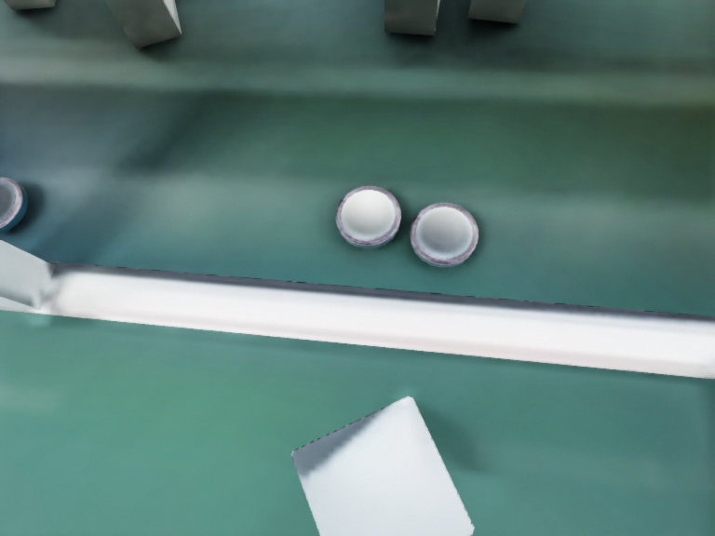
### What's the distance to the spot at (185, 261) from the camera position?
41.2 centimetres

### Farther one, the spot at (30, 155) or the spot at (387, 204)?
the spot at (30, 155)

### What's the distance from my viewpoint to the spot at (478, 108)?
43.7 centimetres

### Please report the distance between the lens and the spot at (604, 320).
36.3 centimetres

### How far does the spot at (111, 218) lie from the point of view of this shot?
43.2 centimetres

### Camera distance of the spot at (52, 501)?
35.5 centimetres

